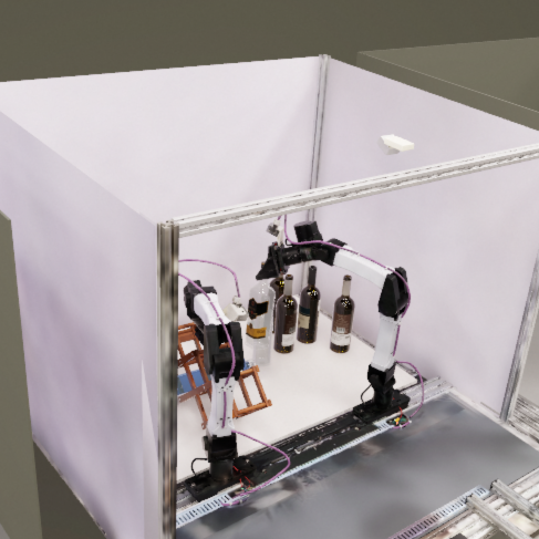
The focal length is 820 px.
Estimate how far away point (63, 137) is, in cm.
239.0
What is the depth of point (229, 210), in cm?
154.1
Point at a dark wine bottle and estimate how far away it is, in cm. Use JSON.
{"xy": [287, 330], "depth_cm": 280.9}
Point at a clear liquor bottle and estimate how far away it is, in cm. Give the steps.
Position in the image: (257, 313)
Opposite edges: (256, 349), (263, 279)
Size in pixels = sqrt((263 - 256)^2 + (349 - 279)^2) = 70 px
Physical size: about 22.6 cm
Depth = focal length * physical size / size in pixels = 820 * 22.6 / 70 = 264.7 cm
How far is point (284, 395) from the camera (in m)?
2.64
